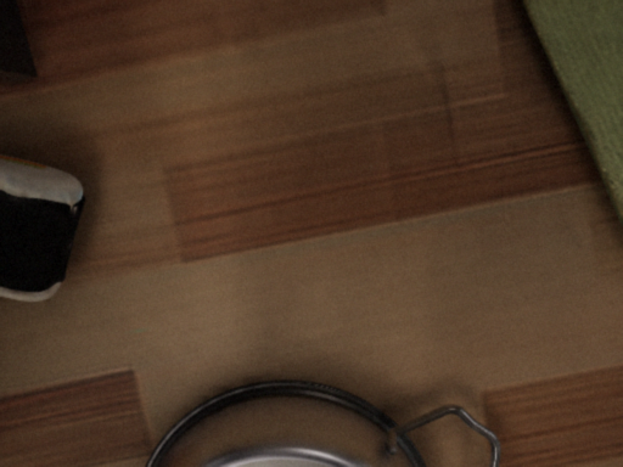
> If you measured straight from the spot at (52, 229) to the spot at (613, 84) with a ruler, what would you get (metres)? Reply in plain English.
0.16 metres or so.
> Is the spot at (606, 178) less than 0.4 metres from the camera? (Y/N)
Y.
> Could you work out the distance between the spot at (274, 421) and the spot at (622, 73) (metres)? Reply in plain English.
They're about 0.14 metres apart.
> Tell me how far into the scene the spot at (622, 73) sits, measured from the camera. (in metres) Reply in plain English.
About 0.19 metres.
> What's the depth of the spot at (52, 229) in this frame (metres)? Reply in plain English.
I'd say 0.18 metres.
> For this image, determine the depth of the spot at (613, 84). (in metres) Reply in plain English.
Roughly 0.19 metres.
> Camera distance of the spot at (274, 421) (metres)? Reply in plain English.
About 0.19 metres from the camera.
